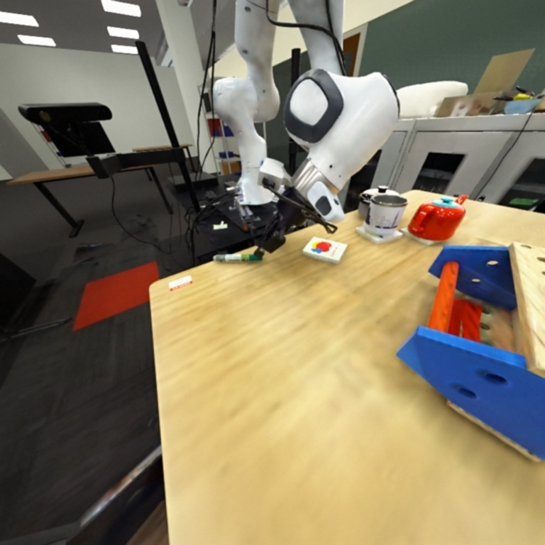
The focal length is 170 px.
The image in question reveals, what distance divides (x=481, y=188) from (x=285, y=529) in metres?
1.604

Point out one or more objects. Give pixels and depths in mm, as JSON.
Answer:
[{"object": "white mug", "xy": [392, 212], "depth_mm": 454}, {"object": "red teapot", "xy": [444, 218], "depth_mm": 435}]

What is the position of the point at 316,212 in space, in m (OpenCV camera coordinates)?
(0.223, -0.302, 0.855)

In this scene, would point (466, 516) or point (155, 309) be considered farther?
point (155, 309)

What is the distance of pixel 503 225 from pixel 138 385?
1.750 metres

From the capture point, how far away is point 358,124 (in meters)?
0.245

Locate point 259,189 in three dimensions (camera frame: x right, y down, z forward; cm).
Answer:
(-5.7, -36.1, 73.4)

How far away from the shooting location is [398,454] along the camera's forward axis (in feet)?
0.600

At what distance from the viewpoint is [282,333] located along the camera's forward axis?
298mm

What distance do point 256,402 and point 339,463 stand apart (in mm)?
106

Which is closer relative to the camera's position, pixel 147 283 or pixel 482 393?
pixel 482 393

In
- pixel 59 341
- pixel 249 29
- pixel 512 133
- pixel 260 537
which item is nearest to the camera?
pixel 260 537

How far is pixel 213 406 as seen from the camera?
22.3cm

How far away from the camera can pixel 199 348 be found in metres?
0.283

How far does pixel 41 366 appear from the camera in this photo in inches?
41.97

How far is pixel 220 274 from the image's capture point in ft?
1.408

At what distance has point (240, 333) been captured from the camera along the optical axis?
0.986 feet

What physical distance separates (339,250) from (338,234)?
11.8cm
